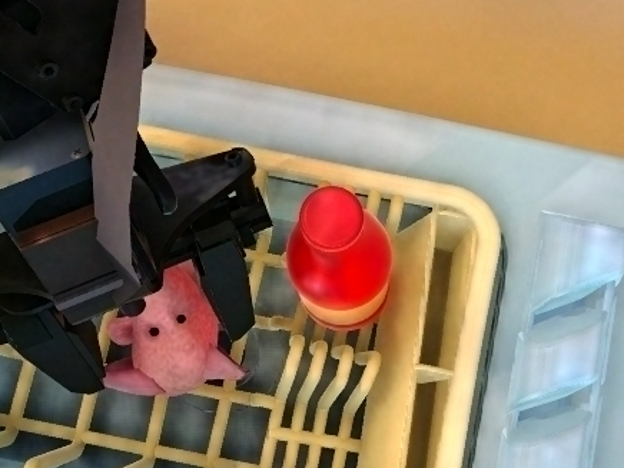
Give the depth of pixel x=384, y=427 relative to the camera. 350 mm
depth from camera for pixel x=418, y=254 354 mm
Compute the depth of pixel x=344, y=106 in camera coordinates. 365 mm
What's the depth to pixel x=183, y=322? 365 mm
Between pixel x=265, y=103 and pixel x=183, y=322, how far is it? 82 mm
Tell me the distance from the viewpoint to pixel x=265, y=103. 365 mm
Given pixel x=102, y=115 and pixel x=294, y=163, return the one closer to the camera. Pixel x=102, y=115
